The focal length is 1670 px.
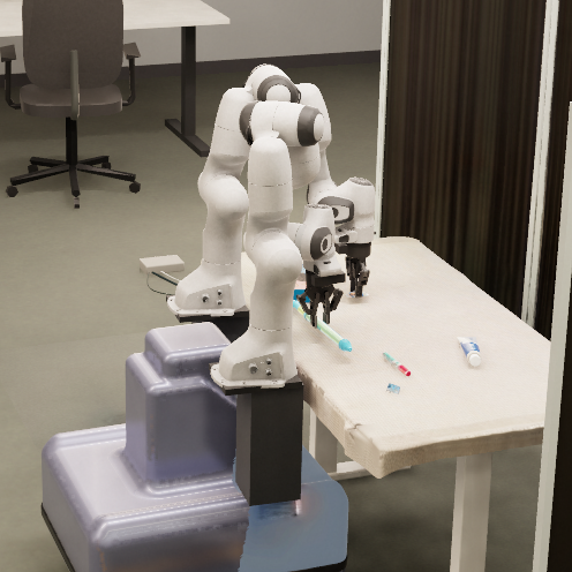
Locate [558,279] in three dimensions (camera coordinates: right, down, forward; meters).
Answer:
(0.513, -0.012, 3.134)

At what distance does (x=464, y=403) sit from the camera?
4.218m

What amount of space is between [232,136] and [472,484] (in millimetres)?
1142

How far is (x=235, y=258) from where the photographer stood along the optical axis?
15.424ft

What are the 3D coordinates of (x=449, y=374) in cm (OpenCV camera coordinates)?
(42.8, 23.2, 438.3)

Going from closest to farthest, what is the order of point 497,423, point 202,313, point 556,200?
point 497,423 → point 202,313 → point 556,200

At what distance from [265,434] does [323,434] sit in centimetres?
99.5

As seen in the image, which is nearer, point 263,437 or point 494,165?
point 263,437

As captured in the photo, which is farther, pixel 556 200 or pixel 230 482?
pixel 556 200

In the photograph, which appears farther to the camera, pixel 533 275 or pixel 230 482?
pixel 533 275

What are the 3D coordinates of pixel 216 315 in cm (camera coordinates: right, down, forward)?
(-19.6, 8.3, 470.2)

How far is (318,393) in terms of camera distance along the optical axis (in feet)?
14.109

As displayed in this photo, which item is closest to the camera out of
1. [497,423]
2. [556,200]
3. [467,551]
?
[497,423]

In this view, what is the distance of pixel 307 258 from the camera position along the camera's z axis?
14.464ft

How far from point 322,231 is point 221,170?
411mm

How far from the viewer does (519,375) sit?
4385 mm

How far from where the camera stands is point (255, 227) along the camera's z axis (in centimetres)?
420.2

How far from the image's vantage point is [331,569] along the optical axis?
14.950ft

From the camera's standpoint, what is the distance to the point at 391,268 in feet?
16.801

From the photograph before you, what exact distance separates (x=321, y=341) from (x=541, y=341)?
0.609 meters

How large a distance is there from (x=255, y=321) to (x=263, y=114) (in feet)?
1.731

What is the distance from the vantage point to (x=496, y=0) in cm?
528.3

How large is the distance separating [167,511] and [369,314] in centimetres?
84.5
